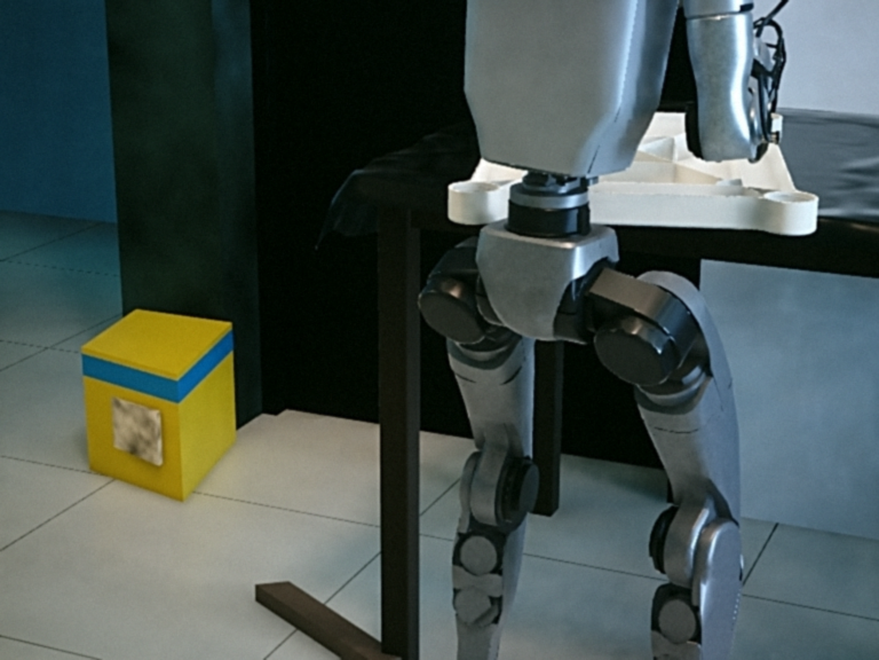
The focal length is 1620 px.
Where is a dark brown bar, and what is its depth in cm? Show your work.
Position in the image: (308, 614)
Endpoints: (315, 641), (335, 612)
Apparent size = √((335 - 315)² + (641 - 612)²) = 35 px
Physical size ≈ 5.5 cm
Distance = focal length × physical size / apparent size = 1620 × 5.5 / 35 = 254.6 cm
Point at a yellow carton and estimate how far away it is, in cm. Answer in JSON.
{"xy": [167, 397], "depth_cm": 288.9}
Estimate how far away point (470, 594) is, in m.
2.041
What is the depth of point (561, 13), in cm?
161.5
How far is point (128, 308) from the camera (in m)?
3.263
